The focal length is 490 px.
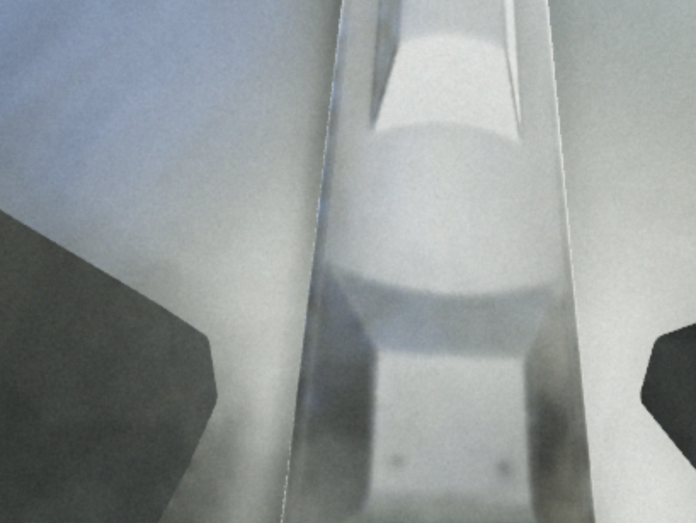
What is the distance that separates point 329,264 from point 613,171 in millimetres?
72

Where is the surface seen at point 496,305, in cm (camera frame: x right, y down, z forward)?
(2.5, 0.8, 8.1)

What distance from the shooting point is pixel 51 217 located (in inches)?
4.34

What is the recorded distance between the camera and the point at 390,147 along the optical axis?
0.315 feet

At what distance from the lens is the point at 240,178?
11.3cm

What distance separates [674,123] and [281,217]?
96 millimetres

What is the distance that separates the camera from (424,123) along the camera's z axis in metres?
0.10

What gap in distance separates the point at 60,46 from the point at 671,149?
15.3 cm

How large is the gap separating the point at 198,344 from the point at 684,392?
0.219ft

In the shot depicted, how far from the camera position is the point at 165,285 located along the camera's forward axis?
0.10 metres

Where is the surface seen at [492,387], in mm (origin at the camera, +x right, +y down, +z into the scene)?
(22, 19, 71)

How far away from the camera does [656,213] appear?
0.11m

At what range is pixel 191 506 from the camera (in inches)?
3.38

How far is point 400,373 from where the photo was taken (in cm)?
7.3

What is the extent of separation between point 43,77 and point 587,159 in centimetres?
13.3

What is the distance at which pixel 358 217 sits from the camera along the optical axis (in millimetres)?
91

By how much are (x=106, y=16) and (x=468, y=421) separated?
135 millimetres

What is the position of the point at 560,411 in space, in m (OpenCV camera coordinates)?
(0.034, 0.024, 0.075)
